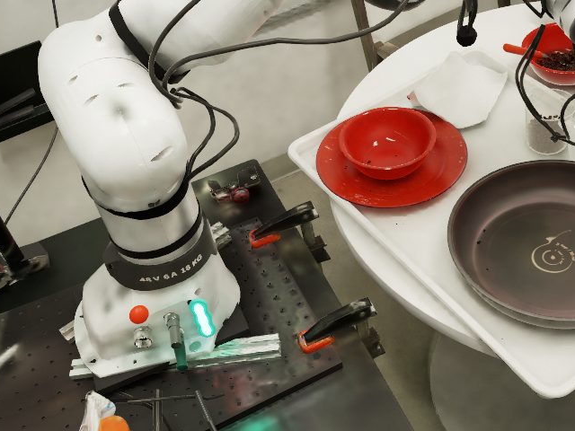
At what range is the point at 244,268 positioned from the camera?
1.109 metres

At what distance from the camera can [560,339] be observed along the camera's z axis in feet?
3.408

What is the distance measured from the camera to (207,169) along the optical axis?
2.288 meters

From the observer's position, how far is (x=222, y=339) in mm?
982

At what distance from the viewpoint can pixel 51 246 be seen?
121.8 centimetres

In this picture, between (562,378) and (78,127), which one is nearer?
(78,127)

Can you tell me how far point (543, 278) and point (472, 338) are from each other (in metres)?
0.143

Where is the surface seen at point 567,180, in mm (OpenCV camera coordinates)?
(440, -54, 1202)

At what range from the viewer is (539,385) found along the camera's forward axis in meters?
0.967

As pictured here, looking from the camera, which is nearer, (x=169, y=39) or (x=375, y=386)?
(x=169, y=39)

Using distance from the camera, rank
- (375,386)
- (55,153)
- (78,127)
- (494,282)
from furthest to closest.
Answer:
(55,153) > (494,282) > (375,386) > (78,127)

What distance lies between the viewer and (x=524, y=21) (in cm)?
156.9

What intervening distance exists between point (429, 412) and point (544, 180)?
0.773 metres

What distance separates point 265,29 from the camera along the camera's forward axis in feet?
6.793

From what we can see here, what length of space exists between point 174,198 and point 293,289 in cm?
29.1

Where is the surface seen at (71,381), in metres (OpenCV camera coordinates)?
(-0.279, 0.214, 1.005)

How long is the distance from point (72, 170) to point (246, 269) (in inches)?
44.74

